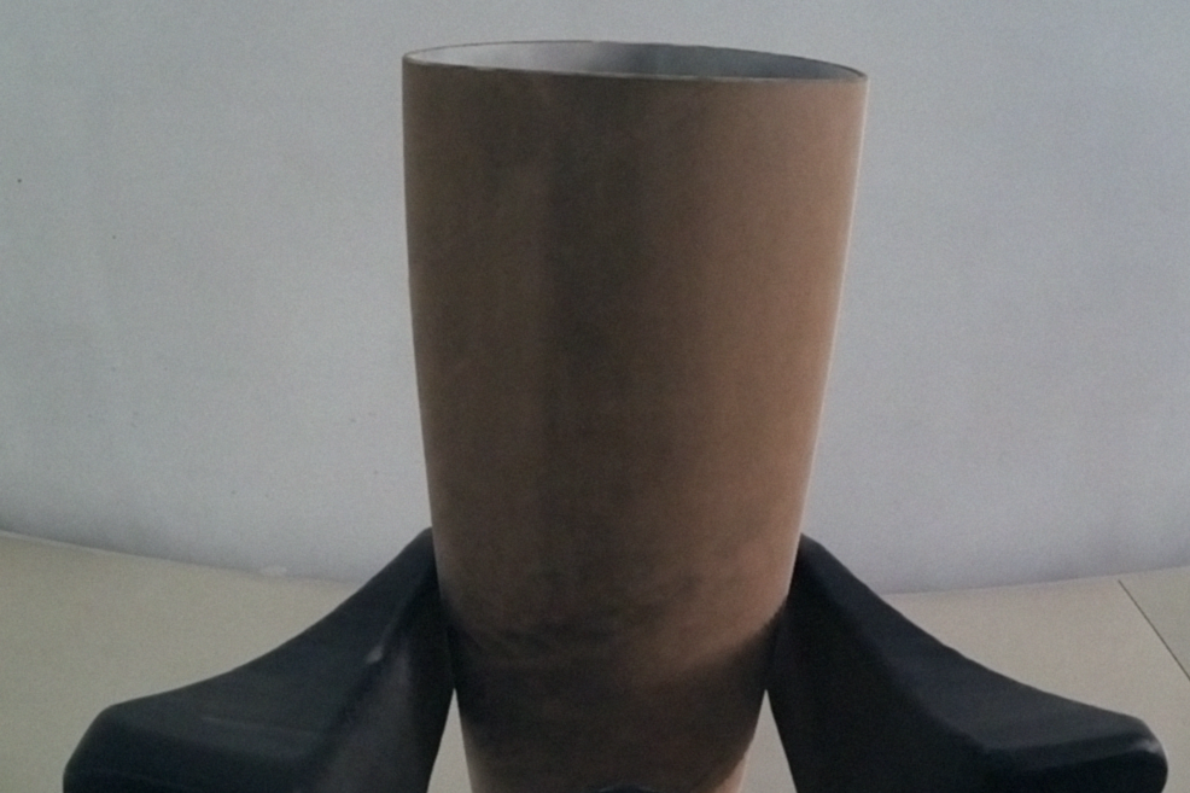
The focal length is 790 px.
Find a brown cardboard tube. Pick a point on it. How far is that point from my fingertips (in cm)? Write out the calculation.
Where the fingertips would meet: at (611, 585), depth ≈ 12.2 cm
Brown cardboard tube: at (659, 178), depth ≈ 6.2 cm
Forward = object depth - fingertip depth = 6.2 - 12.2 = -6.0 cm
Right of the fingertips ≈ 0.6 cm
Down from the fingertips ≈ -5.2 cm
Total distance = sqrt(forward^2 + right^2 + down^2) = sqrt((-6.0)^2 + 0.6^2 + (-5.2)^2) = 8.0 cm
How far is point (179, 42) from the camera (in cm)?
32.7
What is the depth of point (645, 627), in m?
0.083
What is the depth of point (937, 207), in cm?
37.0
